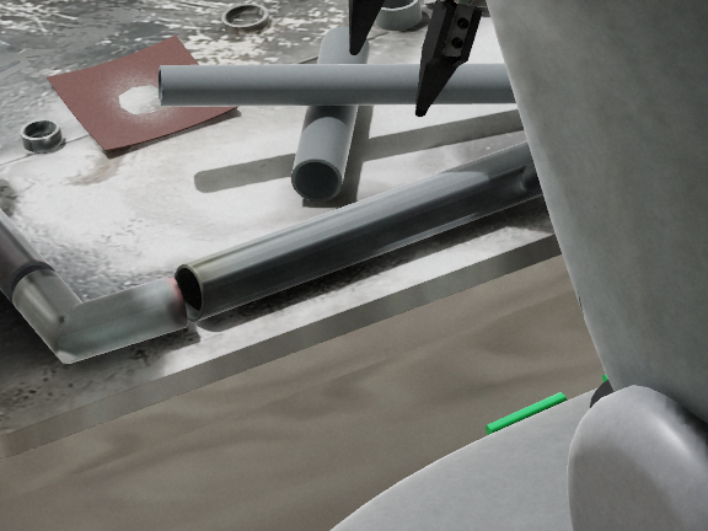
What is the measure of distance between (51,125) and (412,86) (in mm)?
205

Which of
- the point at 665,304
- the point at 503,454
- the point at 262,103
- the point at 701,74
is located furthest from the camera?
the point at 262,103

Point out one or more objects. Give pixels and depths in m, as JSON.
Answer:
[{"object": "brown sandpaper", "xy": [98, 100], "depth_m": 1.805}, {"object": "grey elbow fitting", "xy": [122, 318], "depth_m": 1.589}, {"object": "small grey ring", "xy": [55, 135], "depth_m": 1.766}, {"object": "thick grey pipe", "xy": [479, 186], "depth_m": 1.647}, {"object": "long grey pipe", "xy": [338, 87], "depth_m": 1.708}]

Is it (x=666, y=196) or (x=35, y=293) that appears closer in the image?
(x=666, y=196)

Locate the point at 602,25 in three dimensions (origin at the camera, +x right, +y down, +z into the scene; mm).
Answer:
(85, -82, 1129)

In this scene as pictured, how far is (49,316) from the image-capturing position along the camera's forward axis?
1592mm

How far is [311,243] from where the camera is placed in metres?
1.62

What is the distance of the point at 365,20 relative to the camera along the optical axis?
1630 mm

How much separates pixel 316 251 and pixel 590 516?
368mm

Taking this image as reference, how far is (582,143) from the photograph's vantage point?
47.40 inches

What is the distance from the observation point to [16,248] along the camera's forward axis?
5.369 ft

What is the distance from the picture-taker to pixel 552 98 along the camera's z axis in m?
1.21

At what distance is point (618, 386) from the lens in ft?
4.22

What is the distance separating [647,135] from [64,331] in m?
0.49

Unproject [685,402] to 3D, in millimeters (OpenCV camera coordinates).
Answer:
(123, 51, 1227)

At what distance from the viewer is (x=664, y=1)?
1.11 metres

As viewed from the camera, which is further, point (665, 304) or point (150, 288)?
point (150, 288)

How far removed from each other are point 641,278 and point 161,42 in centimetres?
68.0
